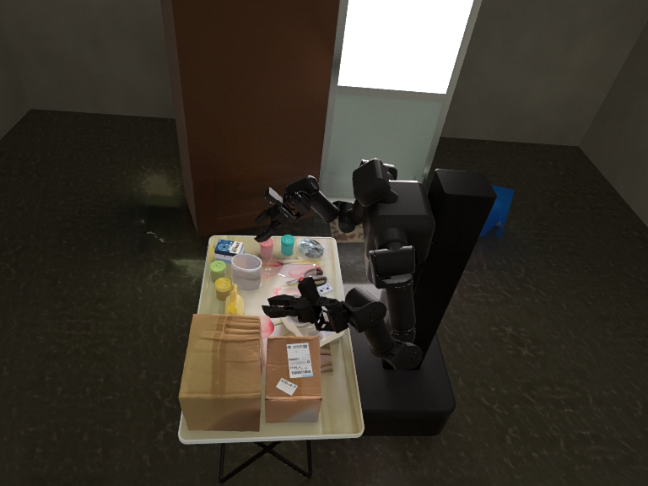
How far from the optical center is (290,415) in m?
1.44

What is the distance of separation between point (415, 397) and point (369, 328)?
2.805ft

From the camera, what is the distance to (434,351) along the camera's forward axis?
2215mm

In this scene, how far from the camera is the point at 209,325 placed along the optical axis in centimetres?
146.3

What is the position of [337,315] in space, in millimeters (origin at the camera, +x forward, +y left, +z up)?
(1278, -37, -208)

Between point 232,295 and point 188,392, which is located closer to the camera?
point 188,392

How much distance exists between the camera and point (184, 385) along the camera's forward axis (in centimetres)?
129.9

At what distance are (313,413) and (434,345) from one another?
3.266 ft

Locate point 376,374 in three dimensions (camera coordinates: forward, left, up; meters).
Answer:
(2.083, -0.245, -0.610)

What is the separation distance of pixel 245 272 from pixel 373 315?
0.71 m

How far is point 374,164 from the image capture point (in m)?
1.47

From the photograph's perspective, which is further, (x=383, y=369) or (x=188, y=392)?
(x=383, y=369)

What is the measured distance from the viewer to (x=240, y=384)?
1.32 meters

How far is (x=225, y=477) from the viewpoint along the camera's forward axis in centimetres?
192.6

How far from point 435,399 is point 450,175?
106.4 cm

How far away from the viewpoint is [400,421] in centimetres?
200.3

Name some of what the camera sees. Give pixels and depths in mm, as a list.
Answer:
- white container (245,278): 1824 mm
- brown cardboard box (286,371): 1442 mm
- clear bottle (293,272): 1916 mm

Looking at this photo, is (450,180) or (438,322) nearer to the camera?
(450,180)
